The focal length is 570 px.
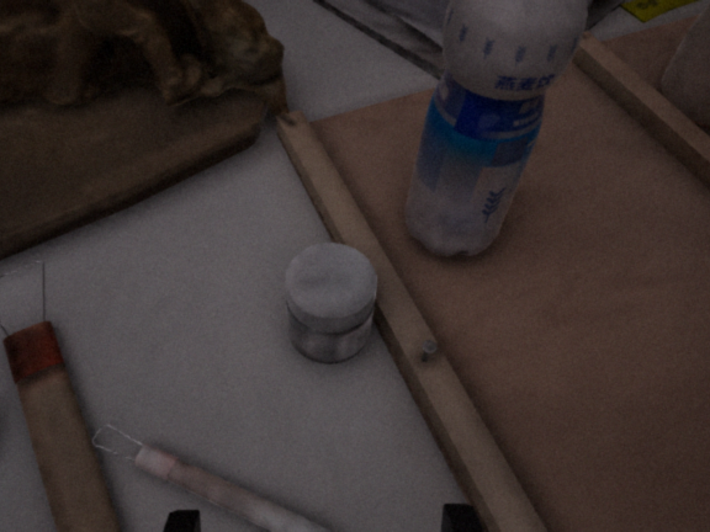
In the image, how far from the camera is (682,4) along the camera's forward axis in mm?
588

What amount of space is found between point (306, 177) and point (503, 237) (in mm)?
143

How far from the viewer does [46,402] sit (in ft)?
1.00

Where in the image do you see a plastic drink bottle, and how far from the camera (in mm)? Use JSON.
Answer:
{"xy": [493, 102], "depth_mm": 282}

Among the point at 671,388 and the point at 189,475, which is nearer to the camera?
the point at 189,475

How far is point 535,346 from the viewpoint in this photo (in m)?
0.35

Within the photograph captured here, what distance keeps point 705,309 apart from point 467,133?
20.3 centimetres

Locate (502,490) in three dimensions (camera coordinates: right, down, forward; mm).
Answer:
(72, 110, 285)

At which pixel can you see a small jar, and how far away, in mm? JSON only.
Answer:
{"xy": [322, 347], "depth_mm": 321}

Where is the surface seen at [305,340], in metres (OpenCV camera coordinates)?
(-0.028, 0.042, 0.321)

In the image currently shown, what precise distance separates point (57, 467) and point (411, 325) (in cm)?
20.3

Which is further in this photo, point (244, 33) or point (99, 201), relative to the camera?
point (244, 33)

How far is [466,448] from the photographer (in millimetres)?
296

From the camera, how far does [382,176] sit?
424 mm

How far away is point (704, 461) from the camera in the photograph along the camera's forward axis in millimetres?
317

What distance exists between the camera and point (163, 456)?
29.3 centimetres

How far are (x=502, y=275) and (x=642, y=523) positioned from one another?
15.6 cm

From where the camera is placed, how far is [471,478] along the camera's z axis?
0.29 meters

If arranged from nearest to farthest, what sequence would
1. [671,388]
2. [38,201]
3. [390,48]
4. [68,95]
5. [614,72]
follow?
1. [671,388]
2. [38,201]
3. [68,95]
4. [614,72]
5. [390,48]
